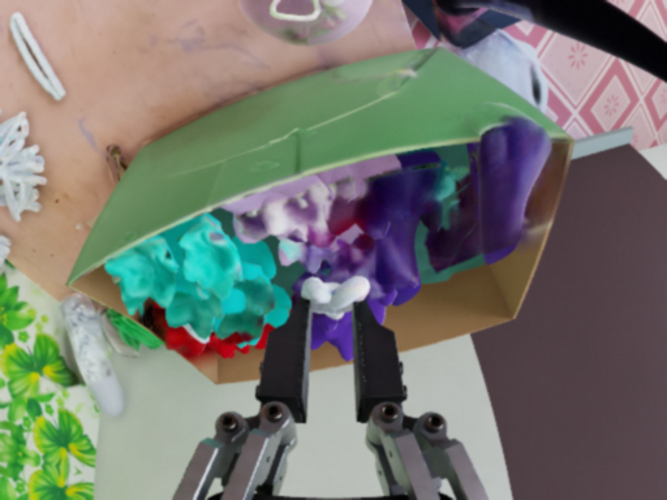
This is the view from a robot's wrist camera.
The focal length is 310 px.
### please estimate depth for the white rod located at (8, 133)
Answer in millimeters. Number only.
152

### please estimate depth for the teal flower located at (136, 268)
Answer in millimeters. Number only.
122

### please estimate depth for the surface at (331, 240)
Answer in millimeters. Number only.
131

### please estimate depth for the lilac flower located at (279, 208)
Answer in millimeters. Number only.
130

### please estimate depth for the surface at (382, 68)
Answer in millimeters. Number only.
166

### please estimate depth for the surface at (172, 268)
Answer in millimeters. Number only.
120

